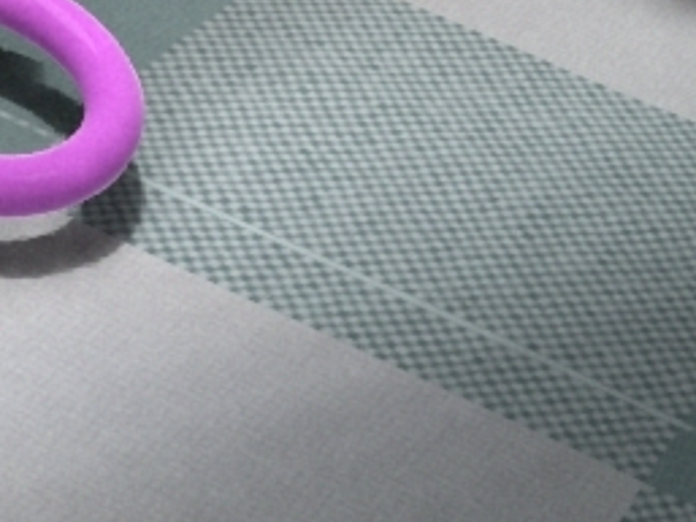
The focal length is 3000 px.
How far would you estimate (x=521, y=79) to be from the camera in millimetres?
377

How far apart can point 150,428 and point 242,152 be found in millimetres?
57

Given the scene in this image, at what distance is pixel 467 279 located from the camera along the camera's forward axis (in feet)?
1.098

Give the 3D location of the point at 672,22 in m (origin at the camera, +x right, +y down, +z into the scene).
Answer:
(0.043, -0.031, 0.400)

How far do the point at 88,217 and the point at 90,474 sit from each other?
4.6 centimetres

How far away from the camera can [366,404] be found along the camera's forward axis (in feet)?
1.017

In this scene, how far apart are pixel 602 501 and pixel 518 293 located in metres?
0.037

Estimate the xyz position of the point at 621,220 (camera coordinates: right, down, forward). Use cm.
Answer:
(3.2, -0.5, 35.3)

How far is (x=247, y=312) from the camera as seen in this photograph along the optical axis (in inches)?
12.56

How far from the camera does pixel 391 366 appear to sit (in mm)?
317

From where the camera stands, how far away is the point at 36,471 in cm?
28.8

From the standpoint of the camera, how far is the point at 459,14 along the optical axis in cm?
38.8

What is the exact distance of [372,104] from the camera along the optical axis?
363 millimetres

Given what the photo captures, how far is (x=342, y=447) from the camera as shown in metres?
0.303

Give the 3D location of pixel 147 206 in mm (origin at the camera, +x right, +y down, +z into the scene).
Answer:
(-22, -6, 332)
